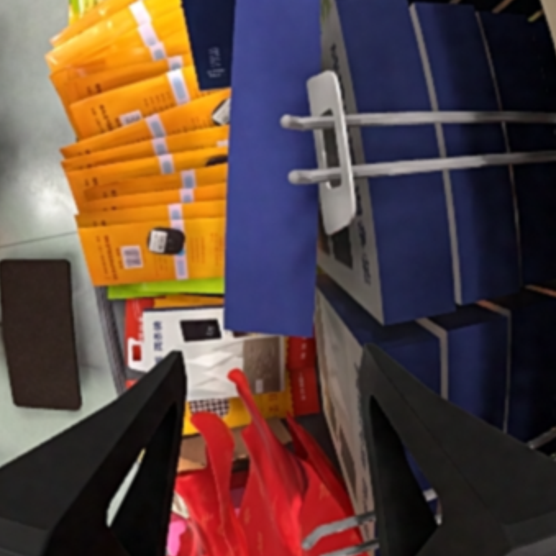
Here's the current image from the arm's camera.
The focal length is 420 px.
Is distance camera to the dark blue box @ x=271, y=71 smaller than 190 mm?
Yes

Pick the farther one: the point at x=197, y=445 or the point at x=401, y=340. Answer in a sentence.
I think the point at x=197, y=445.

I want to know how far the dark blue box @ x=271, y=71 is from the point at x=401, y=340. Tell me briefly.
111 mm or so.

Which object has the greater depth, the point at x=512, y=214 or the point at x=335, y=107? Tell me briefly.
Farther: the point at x=512, y=214

